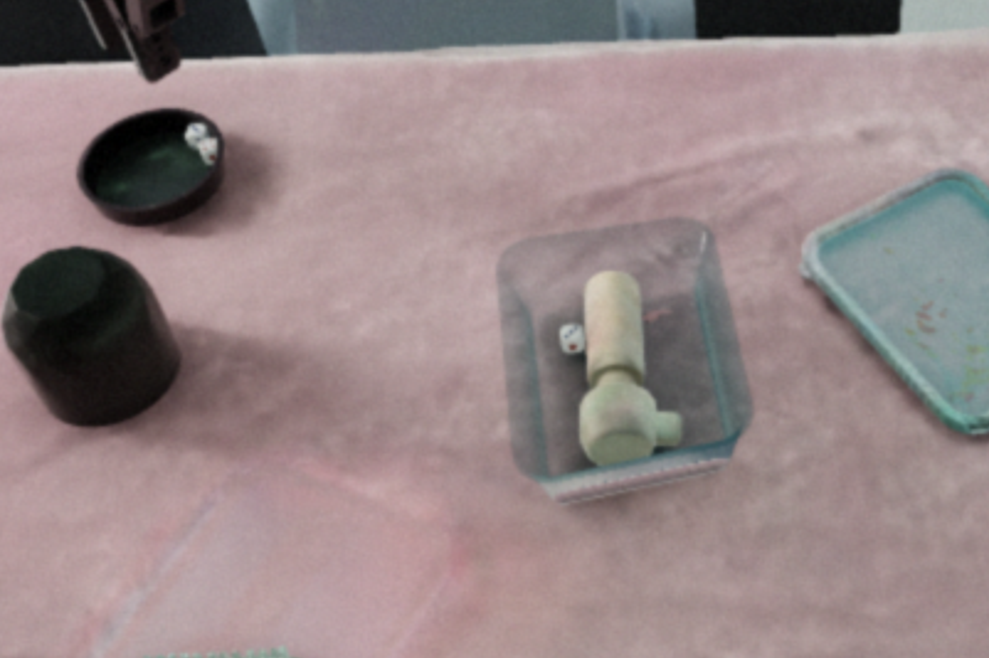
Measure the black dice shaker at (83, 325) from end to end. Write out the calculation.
Actual size ~ 9.1 cm
Opposite edges: (40, 256), (138, 413)
Apparent size = sqrt((138 - 40)**2 + (413 - 256)**2) = 185 px
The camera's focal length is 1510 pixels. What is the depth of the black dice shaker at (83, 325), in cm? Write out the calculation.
Depth = focal length * actual size / apparent size = 1510 * 9.1 / 185 = 74.3 cm
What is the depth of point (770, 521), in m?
0.713
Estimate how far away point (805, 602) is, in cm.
68.7
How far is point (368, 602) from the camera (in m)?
0.698
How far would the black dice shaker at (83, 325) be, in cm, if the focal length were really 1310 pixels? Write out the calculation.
Depth = focal length * actual size / apparent size = 1310 * 9.1 / 185 = 64.4 cm
